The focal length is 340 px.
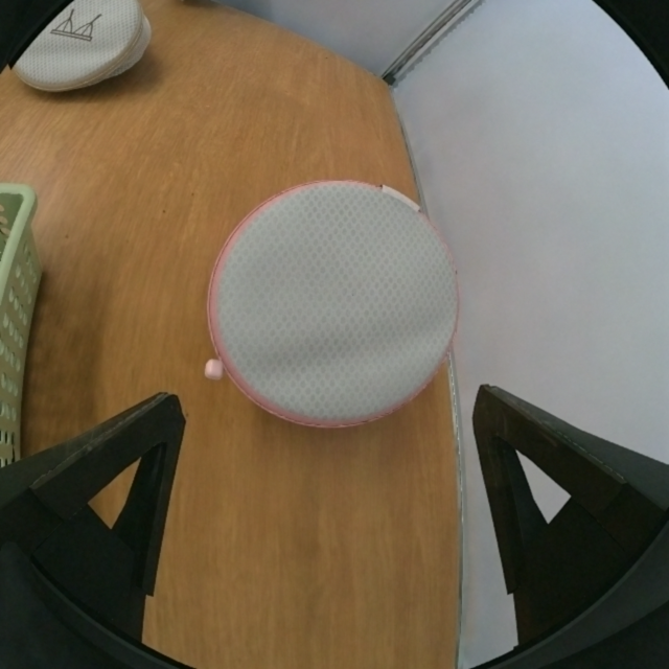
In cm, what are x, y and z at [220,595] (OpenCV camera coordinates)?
(-8.2, 18.6, 18.6)

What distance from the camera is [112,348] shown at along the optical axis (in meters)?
0.208

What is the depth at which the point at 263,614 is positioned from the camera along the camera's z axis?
195 millimetres

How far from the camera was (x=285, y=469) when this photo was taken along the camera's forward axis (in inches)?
9.86

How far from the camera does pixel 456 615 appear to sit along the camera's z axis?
0.282 m

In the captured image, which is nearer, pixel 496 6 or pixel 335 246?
pixel 335 246

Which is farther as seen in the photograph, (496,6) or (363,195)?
(496,6)

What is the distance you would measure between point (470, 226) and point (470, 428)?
28.2 cm

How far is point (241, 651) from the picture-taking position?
0.172 meters

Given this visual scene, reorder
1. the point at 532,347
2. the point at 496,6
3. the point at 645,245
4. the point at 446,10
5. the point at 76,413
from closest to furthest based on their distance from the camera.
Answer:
the point at 76,413 < the point at 645,245 < the point at 532,347 < the point at 496,6 < the point at 446,10

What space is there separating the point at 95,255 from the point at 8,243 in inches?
3.97

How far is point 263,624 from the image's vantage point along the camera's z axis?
191 millimetres

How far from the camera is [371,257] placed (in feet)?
0.650

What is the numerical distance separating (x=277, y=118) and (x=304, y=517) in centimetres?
45.9

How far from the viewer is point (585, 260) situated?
29.8 centimetres

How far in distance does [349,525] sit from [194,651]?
167 millimetres

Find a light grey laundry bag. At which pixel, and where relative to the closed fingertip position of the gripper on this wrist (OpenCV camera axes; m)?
(316,338), offset (-0.008, -0.020, 0.090)

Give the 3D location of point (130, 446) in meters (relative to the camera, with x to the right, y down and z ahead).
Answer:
(-0.049, 0.027, 0.069)
